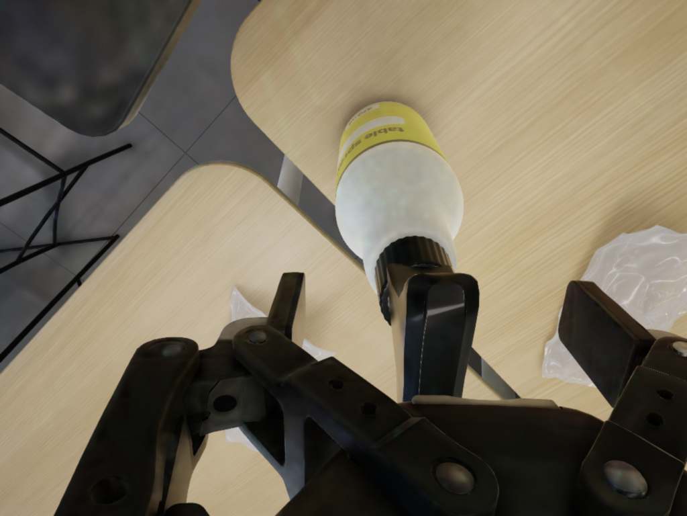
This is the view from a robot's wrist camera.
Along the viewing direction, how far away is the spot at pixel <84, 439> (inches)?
20.0 inches
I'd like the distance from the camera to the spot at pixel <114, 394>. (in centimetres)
9.2 centimetres
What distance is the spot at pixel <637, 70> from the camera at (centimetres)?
33.0 centimetres
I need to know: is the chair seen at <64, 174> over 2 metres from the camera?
nope
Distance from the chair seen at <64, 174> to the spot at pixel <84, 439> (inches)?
33.3 inches
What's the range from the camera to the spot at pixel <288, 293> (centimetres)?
13.9 centimetres
